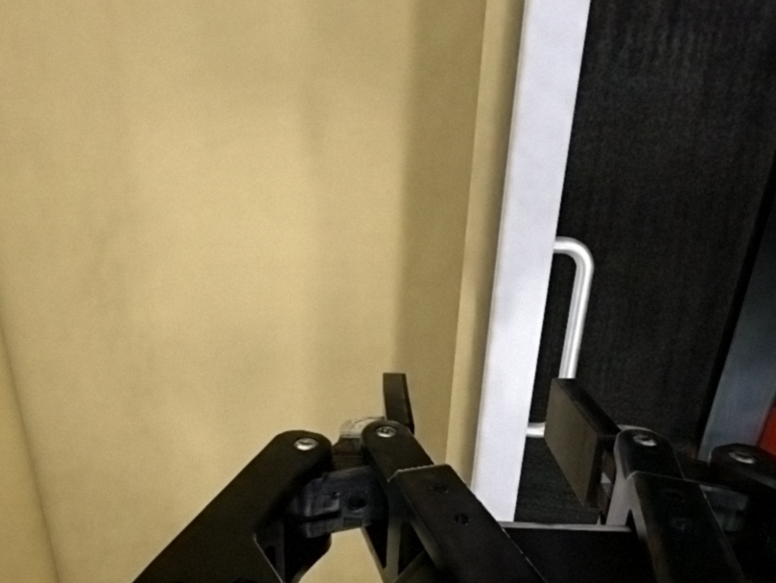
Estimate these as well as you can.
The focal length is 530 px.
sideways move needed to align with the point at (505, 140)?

1.7 cm right.

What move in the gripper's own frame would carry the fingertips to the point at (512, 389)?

2.4 cm right, then 1.4 cm down, then 4.3 cm forward.

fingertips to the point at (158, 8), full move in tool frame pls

15.4 cm left, then 15.2 cm up, then 18.9 cm forward.

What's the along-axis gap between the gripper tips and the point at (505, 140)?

6.2 cm.

